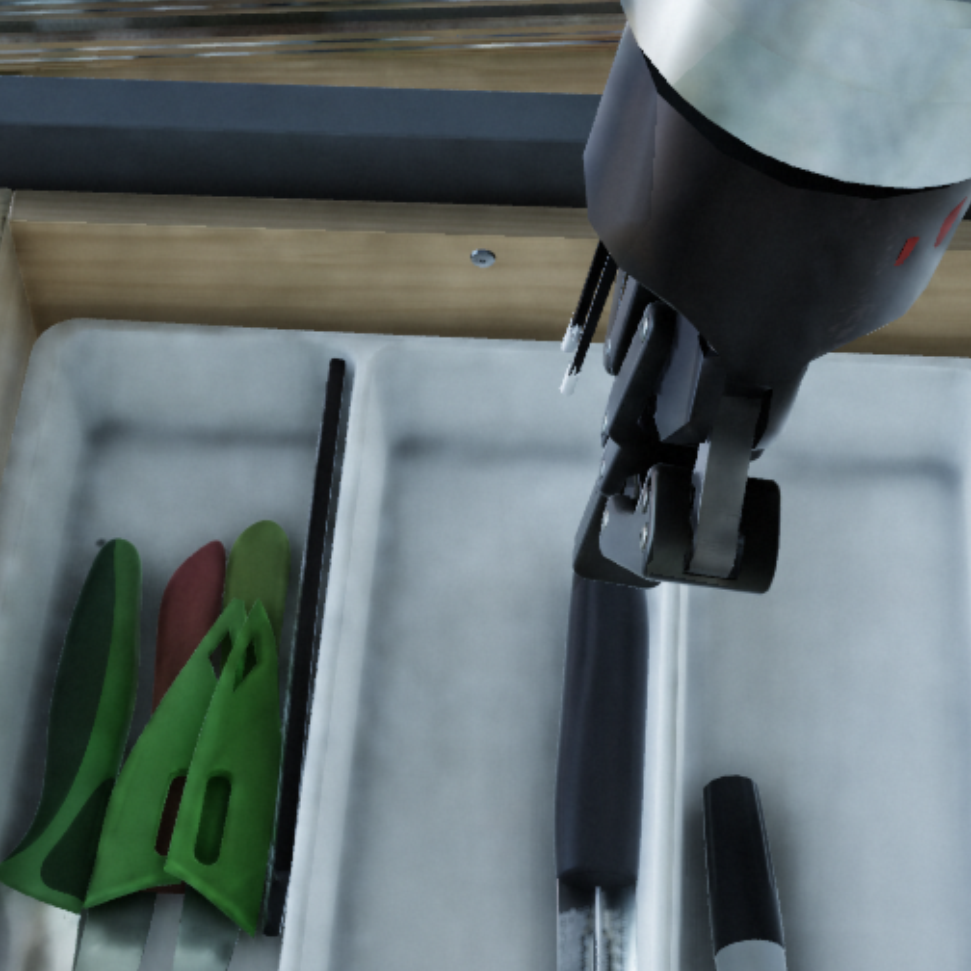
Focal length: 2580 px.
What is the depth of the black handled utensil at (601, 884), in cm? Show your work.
True size ≈ 2.2 cm
Edges: (554, 883), (637, 886)
Size in the image = sqrt((637 - 554)^2 + (886 - 883)^2) = 83 px
Depth = focal length * true size / size in the image = 2580 * 2.2 / 83 = 68.4 cm
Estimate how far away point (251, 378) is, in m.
0.78
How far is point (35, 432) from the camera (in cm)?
74.1
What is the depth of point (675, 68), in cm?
45.4
